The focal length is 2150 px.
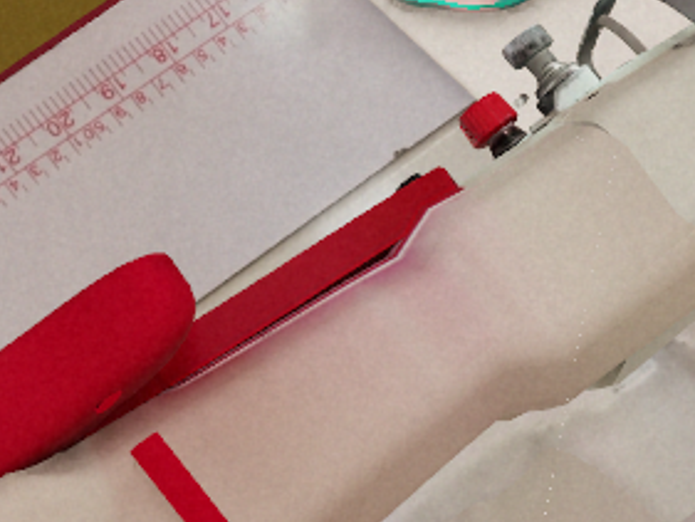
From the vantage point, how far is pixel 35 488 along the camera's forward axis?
551 mm

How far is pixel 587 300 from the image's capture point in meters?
0.577

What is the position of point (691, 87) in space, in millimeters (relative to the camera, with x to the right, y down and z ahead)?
(94, -47, 596)

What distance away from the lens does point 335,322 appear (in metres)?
0.573

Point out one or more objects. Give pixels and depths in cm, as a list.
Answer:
- red thread tension knob [481, 115]: 71.2 cm

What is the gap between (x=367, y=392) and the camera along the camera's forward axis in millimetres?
564

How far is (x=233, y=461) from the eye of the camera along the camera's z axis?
556 millimetres

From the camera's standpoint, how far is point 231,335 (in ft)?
1.950

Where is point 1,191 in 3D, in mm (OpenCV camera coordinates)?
(-133, -27, 823)

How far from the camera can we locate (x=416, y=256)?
23.30 inches

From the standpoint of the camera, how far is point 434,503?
0.808 metres
